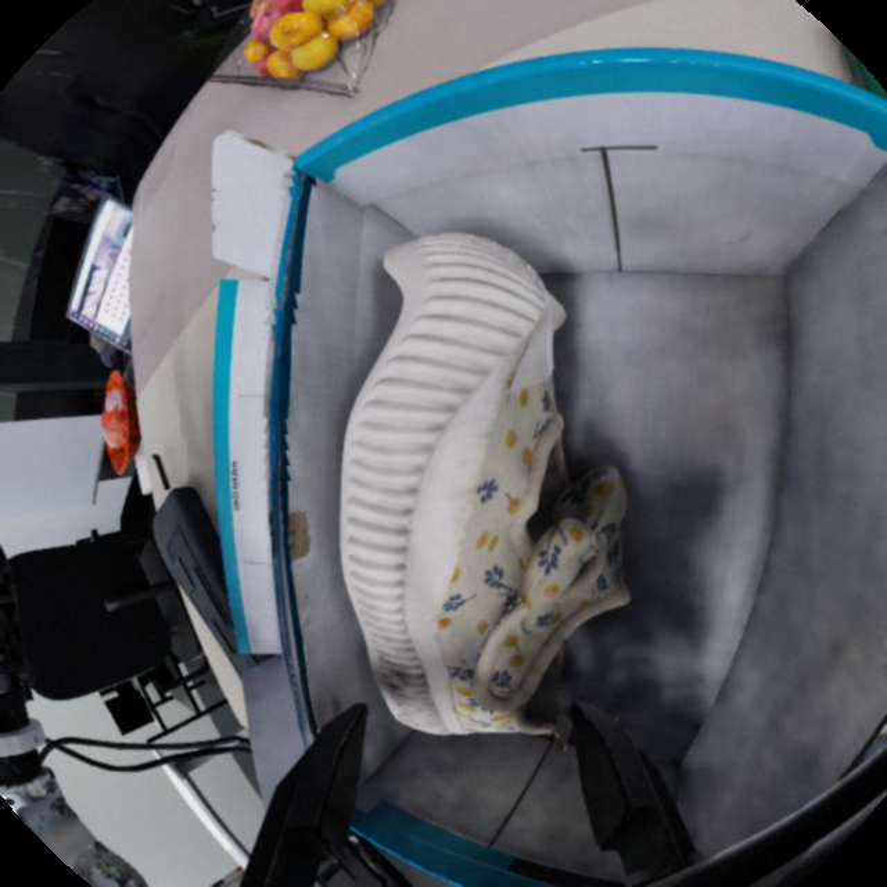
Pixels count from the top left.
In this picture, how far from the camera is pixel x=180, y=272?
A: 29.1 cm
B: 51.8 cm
A

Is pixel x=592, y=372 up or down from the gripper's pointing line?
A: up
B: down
A

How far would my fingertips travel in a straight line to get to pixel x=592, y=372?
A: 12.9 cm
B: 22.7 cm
A

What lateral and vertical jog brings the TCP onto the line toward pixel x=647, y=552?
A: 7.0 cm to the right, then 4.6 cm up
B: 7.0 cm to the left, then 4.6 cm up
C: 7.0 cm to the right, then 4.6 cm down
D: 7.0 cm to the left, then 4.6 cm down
A

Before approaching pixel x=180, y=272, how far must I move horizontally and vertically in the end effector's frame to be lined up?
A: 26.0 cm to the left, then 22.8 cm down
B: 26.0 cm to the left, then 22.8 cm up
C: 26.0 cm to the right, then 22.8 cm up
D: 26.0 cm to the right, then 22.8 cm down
B

